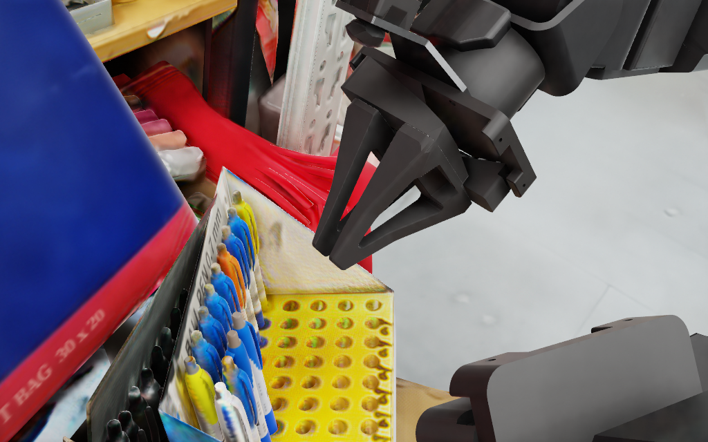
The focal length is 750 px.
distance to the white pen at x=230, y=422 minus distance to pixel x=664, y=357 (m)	0.16
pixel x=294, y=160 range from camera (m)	0.81
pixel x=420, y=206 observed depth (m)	0.40
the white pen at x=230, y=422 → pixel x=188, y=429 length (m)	0.02
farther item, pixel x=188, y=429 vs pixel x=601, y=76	pixel x=601, y=76
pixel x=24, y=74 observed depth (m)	0.39
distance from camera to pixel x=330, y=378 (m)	0.45
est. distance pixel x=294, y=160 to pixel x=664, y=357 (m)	0.66
